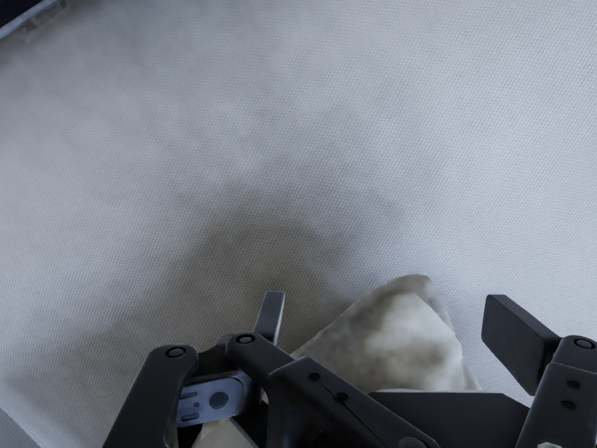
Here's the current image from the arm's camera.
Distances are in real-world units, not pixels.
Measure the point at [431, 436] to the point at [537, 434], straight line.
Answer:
Close to 0.8 inches.
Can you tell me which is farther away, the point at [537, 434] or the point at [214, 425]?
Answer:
The point at [214, 425] is the farther one.
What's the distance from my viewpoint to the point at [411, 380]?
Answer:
4.7 inches.
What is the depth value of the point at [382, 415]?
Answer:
Close to 2.9 inches.
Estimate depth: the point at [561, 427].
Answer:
Its depth is about 2.9 inches.
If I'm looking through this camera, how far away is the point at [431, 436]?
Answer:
The depth is 3.1 inches.
